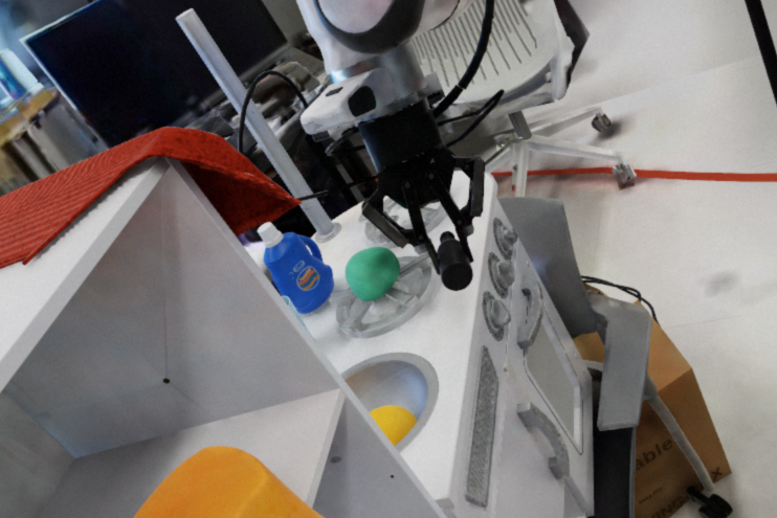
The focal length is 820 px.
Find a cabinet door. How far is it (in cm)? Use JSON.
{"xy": [539, 509], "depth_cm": 90.2}
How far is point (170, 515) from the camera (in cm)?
50.4
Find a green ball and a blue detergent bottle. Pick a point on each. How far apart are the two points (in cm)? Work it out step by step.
Green ball: at (372, 276), depth ~ 93.3 cm
Blue detergent bottle: at (313, 285), depth ~ 102.4 cm
Offset in the image plane ~ 8.3 cm
Depth offset = 102.4 - 93.3 = 9.1 cm
Total distance = sqrt(offset in the image plane**2 + depth offset**2) = sqrt(8.3**2 + 9.1**2) = 12.3 cm
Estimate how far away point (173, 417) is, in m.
0.664
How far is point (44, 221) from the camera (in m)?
0.486
